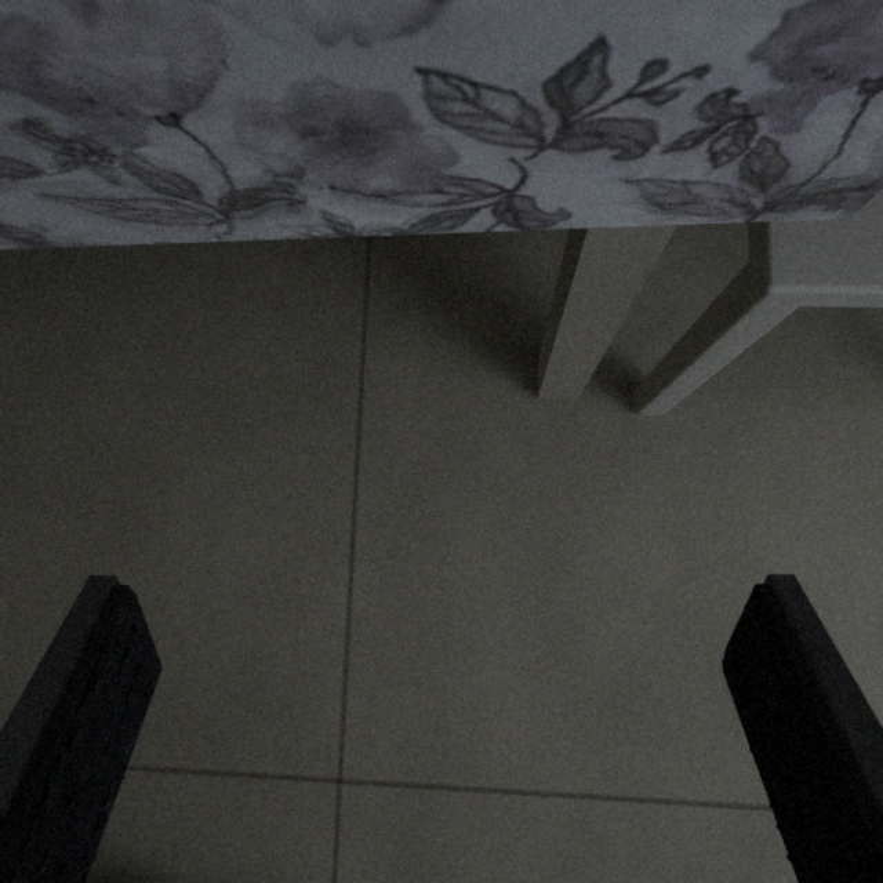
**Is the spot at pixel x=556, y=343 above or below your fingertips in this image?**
Above

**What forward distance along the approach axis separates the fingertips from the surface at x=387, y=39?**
146 mm

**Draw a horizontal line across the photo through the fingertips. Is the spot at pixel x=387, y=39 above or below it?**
Above

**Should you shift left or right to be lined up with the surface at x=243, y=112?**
Left

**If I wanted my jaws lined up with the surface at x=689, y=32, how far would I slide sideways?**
Right by 66 mm

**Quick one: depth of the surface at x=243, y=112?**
224 mm

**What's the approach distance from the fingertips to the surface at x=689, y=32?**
145 mm

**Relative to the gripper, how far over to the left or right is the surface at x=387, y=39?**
Left by 15 mm

